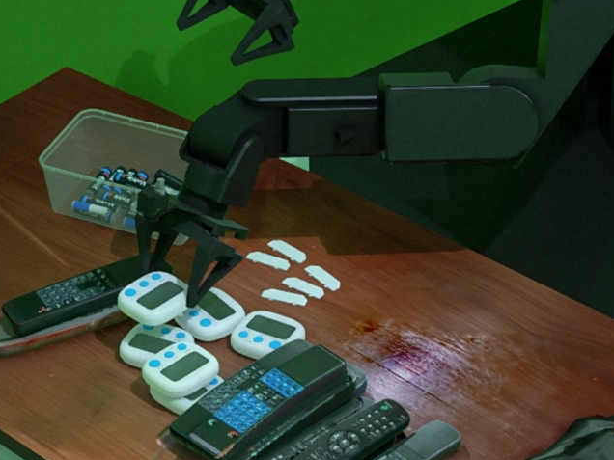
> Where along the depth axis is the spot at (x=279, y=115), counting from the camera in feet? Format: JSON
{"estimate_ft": 11.8}
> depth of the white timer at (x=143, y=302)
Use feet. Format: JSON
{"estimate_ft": 11.7}
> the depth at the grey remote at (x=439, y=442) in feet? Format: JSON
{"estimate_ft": 11.4}
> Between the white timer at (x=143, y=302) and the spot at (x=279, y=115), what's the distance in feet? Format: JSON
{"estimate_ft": 0.8}
